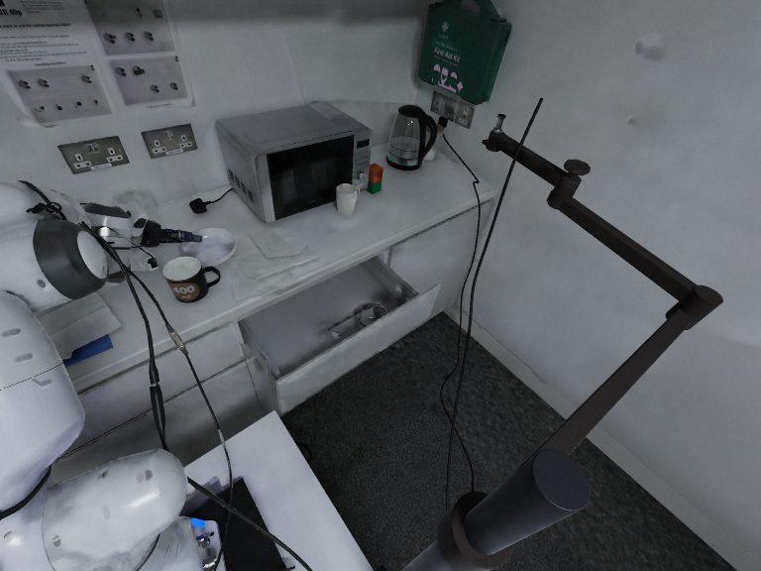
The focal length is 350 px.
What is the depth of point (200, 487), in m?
0.518
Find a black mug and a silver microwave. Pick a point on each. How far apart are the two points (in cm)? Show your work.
Black mug: at (185, 288), depth ≈ 89.8 cm
Silver microwave: at (259, 166), depth ≈ 103.3 cm
Difference across the image ≈ 38.8 cm
Depth difference = 103.3 - 89.8 = 13.5 cm
Straight-line distance = √(difference across the image² + depth difference²) = √(38.8² + 13.5²) = 41.1 cm
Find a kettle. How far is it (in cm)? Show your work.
Pixel: (400, 140)
Edge pixels: (391, 129), (433, 144)
Size in pixels = √((433 - 391)² + (144 - 129)²) = 45 px
Actual size ≈ 19.4 cm
Depth = focal length × actual size / size in pixels = 350 × 19.4 / 45 = 150.9 cm
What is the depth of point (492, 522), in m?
0.216
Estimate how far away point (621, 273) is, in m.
1.285
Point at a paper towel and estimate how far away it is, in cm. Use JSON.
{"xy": [247, 288], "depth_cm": 98.9}
